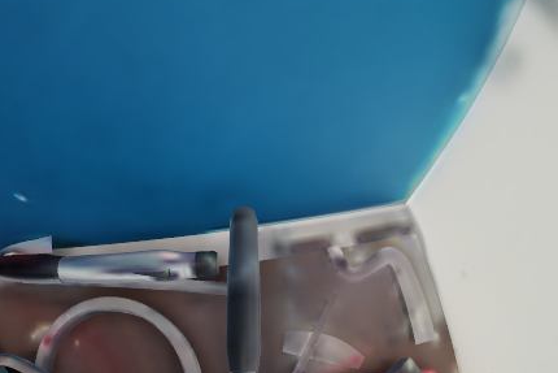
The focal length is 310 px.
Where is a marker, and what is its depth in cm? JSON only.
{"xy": [152, 259], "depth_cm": 14.4}
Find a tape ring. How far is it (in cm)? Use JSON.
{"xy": [70, 321], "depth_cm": 13.4}
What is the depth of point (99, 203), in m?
0.132
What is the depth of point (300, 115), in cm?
10.4
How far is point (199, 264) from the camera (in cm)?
14.7
